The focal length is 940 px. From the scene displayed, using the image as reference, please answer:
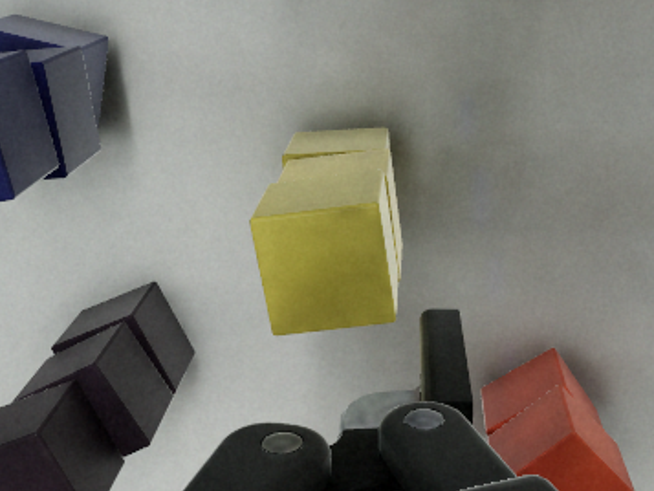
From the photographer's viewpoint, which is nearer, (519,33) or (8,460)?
(8,460)

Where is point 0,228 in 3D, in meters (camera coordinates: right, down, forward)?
(-0.093, -0.005, 0.273)

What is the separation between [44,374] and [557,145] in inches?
5.77

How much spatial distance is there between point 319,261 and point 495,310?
99 mm

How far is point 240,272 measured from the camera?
0.27 m

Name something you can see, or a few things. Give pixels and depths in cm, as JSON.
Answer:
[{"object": "yellow block", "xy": [378, 140], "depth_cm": 23.8}, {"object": "red block", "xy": [495, 405], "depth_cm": 26.1}, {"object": "yellow cube", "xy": [310, 222], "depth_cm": 18.2}, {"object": "dark blue cube", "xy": [54, 70], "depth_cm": 20.9}, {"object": "dark purple cube", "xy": [123, 409], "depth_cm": 23.0}, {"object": "black block", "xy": [158, 332], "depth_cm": 26.1}]

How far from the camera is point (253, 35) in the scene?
0.814ft

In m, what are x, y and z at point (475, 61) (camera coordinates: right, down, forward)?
(0.039, -0.048, 0.245)

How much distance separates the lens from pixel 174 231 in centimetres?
26.9

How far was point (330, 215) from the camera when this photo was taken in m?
0.18

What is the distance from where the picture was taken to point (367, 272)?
184mm

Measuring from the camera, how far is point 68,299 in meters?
0.28

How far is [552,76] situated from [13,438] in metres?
0.16

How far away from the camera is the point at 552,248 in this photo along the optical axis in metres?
0.26

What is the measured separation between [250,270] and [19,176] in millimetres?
93

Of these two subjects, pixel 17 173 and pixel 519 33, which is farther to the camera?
pixel 519 33

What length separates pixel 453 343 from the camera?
14.7cm

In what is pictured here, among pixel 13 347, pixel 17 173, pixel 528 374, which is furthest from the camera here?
pixel 13 347
